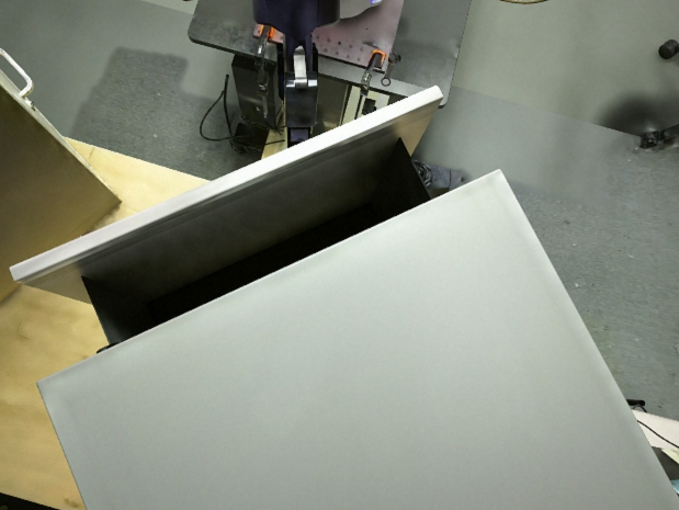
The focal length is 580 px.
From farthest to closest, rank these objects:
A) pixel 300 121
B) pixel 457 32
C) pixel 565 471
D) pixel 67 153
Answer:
pixel 457 32, pixel 67 153, pixel 300 121, pixel 565 471

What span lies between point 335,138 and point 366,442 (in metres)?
0.24

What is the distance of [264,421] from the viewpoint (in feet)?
1.35

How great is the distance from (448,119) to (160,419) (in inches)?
76.42

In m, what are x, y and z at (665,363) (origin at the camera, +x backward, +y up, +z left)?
(-2.056, -0.384, -1.153)

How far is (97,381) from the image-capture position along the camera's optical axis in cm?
40.9

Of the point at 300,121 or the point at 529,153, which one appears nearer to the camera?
the point at 300,121

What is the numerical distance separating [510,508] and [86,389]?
31.1cm

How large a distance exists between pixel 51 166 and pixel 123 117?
1.32 meters

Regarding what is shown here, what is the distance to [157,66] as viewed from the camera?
6.950ft

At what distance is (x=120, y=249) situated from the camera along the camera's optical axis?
1.613 ft

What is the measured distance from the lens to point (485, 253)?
1.473 ft

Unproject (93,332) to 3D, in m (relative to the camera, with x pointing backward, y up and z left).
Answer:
(-1.072, -0.143, 0.451)

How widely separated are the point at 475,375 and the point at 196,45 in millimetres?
2018

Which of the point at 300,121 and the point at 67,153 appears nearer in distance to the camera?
the point at 300,121

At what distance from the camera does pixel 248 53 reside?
129.3cm

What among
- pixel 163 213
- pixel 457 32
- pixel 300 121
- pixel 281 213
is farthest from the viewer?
pixel 457 32

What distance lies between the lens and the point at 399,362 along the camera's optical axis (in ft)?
1.41

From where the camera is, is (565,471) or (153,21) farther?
(153,21)

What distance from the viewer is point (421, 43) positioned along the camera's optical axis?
4.345 ft

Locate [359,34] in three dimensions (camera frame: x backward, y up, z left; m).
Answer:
(-1.306, 0.495, -0.044)

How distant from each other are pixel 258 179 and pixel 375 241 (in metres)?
0.12

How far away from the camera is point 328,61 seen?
4.269ft
